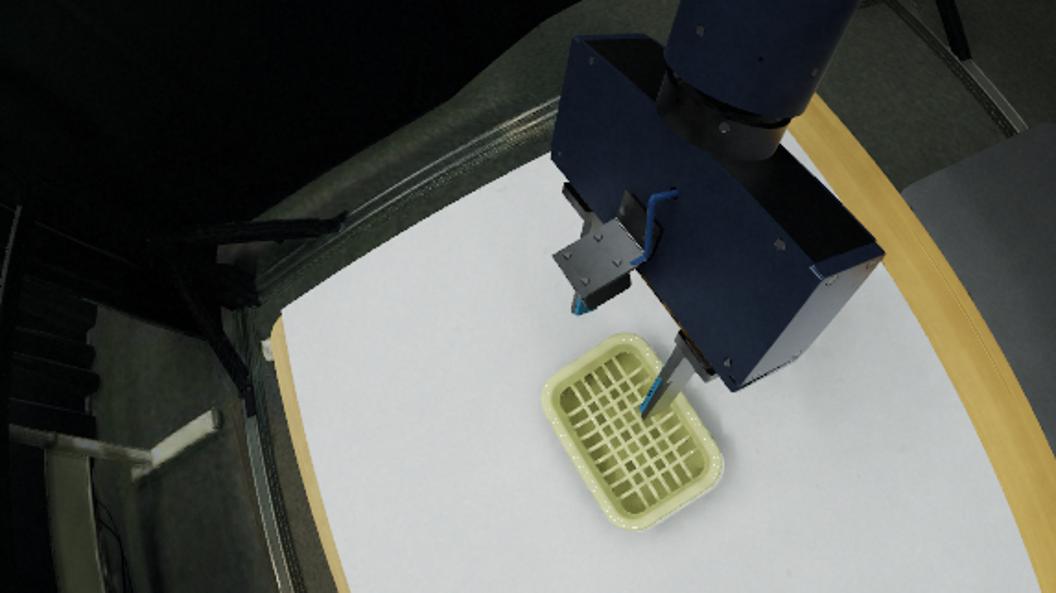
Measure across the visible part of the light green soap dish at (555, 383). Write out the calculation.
Real span ≈ 12.3 cm
Edges: (579, 357), (681, 509)
Span in pixels = √((681 − 579)² + (509 − 357)²) = 183 px
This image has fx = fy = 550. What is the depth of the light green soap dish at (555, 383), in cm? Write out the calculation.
Distance from the camera = focal length × real span / span in pixels = 550 × 12.3 / 183 = 37.0 cm
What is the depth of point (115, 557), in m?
1.311
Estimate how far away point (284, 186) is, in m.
1.388
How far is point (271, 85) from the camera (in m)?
1.085
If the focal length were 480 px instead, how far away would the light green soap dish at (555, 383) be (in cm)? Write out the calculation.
Distance from the camera = focal length × real span / span in pixels = 480 × 12.3 / 183 = 32.3 cm
